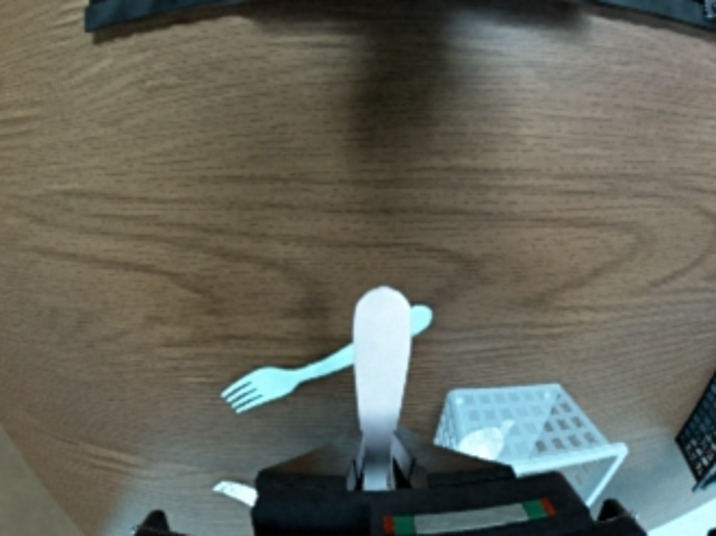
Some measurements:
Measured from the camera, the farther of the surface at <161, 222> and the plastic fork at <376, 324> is the surface at <161, 222>.
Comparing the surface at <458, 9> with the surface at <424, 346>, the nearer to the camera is the surface at <458, 9>.
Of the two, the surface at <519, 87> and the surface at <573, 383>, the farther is the surface at <573, 383>.
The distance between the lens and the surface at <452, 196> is 22.7cm.
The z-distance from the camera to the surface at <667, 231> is 23.8cm.
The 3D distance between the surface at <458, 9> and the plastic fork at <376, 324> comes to 17.4cm.
